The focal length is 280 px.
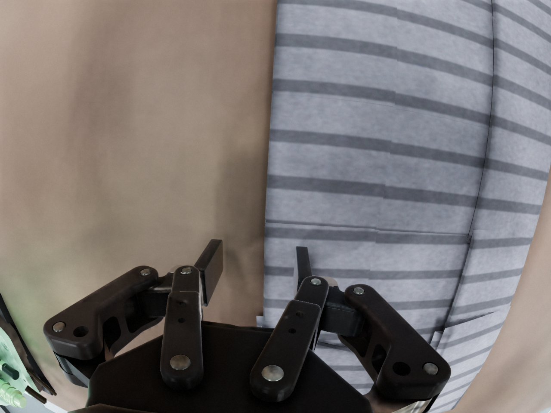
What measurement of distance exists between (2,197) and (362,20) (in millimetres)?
329

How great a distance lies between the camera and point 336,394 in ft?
0.21

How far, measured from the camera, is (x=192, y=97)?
14.8 centimetres

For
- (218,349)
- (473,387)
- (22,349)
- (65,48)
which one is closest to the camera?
(218,349)

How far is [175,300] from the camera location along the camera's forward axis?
9.1 centimetres

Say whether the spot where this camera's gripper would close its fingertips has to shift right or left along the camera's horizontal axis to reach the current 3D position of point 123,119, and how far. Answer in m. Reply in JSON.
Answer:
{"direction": "left", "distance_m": 0.087}

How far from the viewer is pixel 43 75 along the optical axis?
0.14 metres

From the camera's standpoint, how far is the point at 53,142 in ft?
0.53

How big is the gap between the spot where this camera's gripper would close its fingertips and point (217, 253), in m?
0.03

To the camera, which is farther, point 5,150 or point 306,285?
point 5,150

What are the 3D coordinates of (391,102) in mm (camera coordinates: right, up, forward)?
(64, 57, 138)

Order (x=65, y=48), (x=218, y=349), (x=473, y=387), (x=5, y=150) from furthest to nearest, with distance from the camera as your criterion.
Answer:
(x=473, y=387)
(x=5, y=150)
(x=65, y=48)
(x=218, y=349)

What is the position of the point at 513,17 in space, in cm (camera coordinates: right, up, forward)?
(15.8, 12.5, 10.6)

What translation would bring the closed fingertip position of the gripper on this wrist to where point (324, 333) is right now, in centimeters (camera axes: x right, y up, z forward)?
(4.5, -6.1, 2.0)

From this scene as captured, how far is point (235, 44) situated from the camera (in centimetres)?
13.8

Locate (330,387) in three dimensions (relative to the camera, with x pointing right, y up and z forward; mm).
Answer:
(15, -50, 66)

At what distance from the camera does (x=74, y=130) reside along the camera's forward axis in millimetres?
157

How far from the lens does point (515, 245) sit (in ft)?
0.50

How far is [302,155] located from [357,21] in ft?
0.27

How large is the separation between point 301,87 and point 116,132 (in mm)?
120

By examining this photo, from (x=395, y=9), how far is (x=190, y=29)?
0.12m

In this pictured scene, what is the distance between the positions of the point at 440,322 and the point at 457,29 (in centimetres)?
20.8

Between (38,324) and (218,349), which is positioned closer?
(218,349)

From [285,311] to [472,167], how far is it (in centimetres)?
14.5

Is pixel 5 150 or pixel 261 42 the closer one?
pixel 261 42

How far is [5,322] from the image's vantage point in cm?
22.2

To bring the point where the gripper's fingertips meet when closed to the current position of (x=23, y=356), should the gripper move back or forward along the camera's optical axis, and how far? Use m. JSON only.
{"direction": "forward", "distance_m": 0.073}
